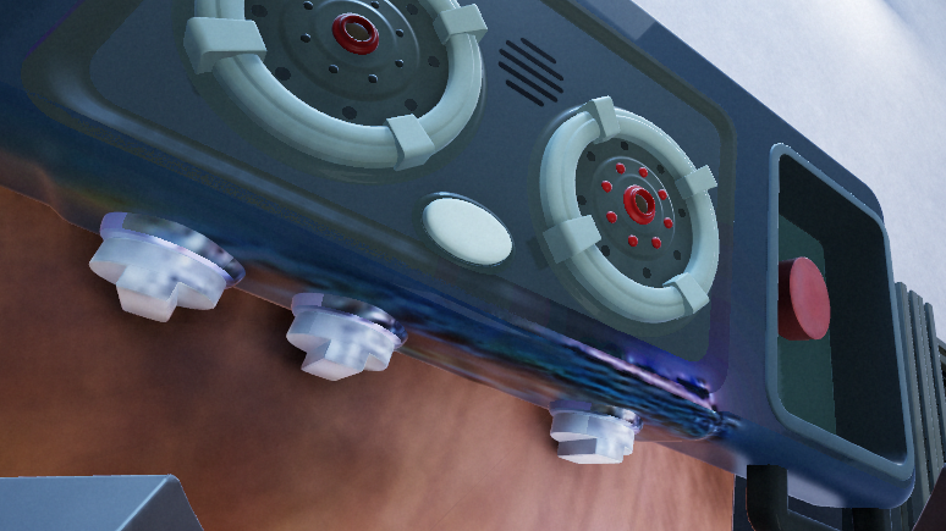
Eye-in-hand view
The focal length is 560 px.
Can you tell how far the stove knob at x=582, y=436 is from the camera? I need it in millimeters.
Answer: 185
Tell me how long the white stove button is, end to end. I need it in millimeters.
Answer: 28
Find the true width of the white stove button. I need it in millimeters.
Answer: 17
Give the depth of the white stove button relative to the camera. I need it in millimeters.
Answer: 165
